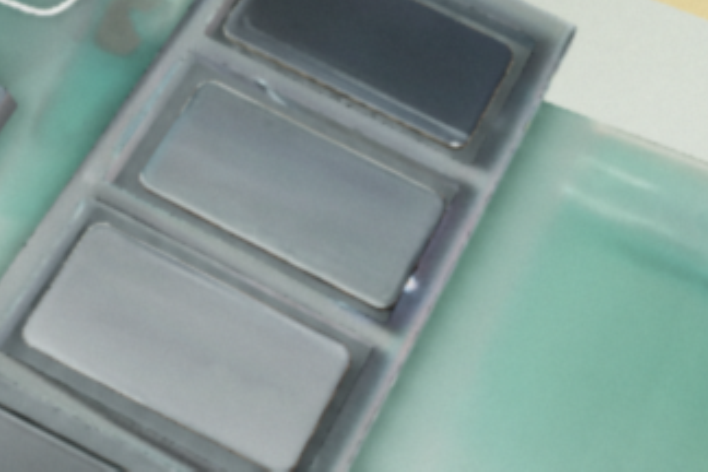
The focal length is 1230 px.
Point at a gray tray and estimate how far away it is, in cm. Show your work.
Position in the image: (116, 197)
Edge pixels: (87, 155), (399, 372)
Apparent span = sqrt((399 - 87)^2 + (372 - 155)^2) = 380 px
Real span ≈ 20.7 cm
Distance from the camera = focal length * real span / apparent span = 1230 * 20.7 / 380 = 67.0 cm
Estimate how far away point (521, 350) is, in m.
0.67
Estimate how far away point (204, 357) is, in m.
0.64
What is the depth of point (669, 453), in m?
0.66
